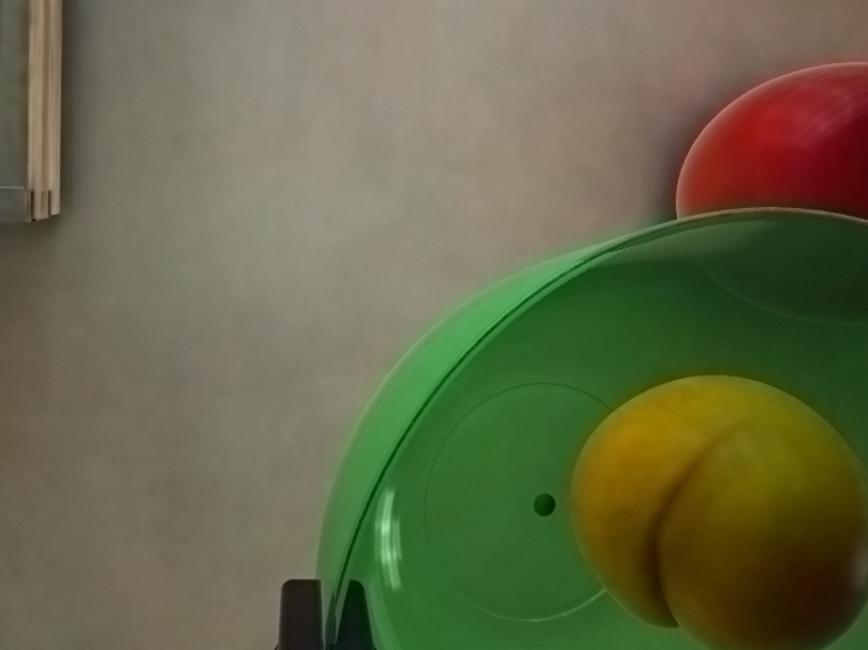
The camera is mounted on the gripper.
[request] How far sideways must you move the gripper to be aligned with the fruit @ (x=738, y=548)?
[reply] 8.1cm right
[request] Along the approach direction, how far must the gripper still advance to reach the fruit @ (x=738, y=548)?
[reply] About 1.5cm
